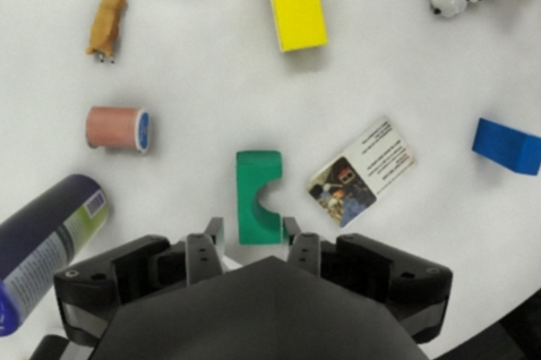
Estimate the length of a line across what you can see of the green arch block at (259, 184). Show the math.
Physical span ≈ 6.6 cm
Edges: (259, 150), (259, 244)
Span in the image = 244 - 150 = 94 px
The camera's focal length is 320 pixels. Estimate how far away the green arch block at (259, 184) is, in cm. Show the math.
Distance from the camera = focal length · physical span / span in the image = 320 · 6.6 / 94 = 22.5 cm
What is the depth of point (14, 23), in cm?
20.2
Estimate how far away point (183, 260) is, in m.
0.131
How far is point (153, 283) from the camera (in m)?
0.129
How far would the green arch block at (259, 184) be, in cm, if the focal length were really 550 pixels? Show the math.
Distance from the camera = focal length · physical span / span in the image = 550 · 6.6 / 94 = 38.6 cm
